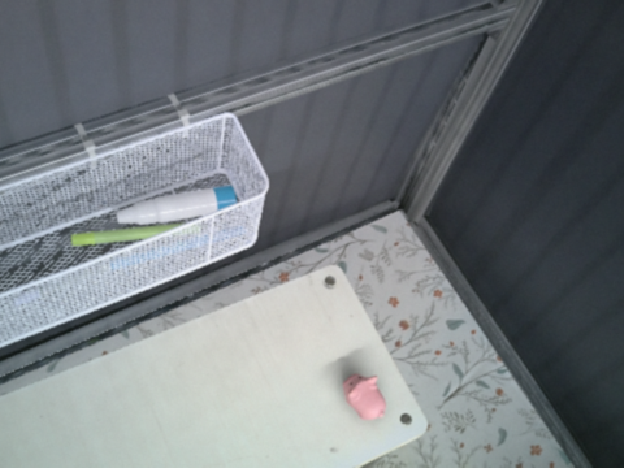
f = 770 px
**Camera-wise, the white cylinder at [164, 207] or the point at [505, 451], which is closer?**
The white cylinder at [164, 207]

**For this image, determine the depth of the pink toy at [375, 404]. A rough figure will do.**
73 cm

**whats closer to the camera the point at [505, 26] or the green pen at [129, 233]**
The green pen at [129, 233]

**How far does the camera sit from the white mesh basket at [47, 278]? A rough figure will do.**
65 cm

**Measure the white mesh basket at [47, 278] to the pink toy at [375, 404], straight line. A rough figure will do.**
32 cm

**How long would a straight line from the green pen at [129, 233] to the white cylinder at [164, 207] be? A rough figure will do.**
4 cm

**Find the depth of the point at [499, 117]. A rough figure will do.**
105 cm

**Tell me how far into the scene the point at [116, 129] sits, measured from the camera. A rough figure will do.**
73 cm

